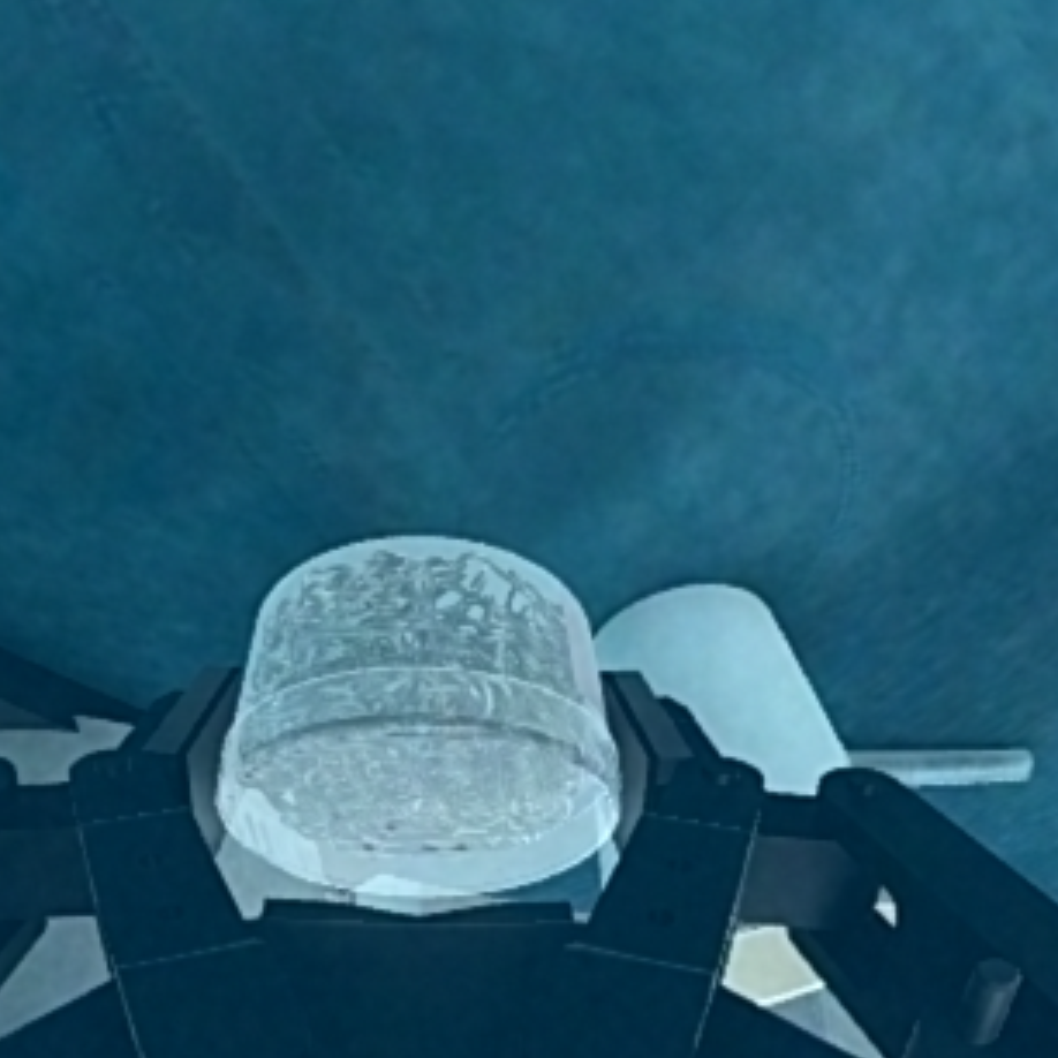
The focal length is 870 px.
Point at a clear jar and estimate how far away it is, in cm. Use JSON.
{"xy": [326, 627], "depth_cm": 12.1}
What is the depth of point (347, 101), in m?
0.134
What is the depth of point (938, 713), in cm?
28.0
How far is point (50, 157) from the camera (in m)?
0.133
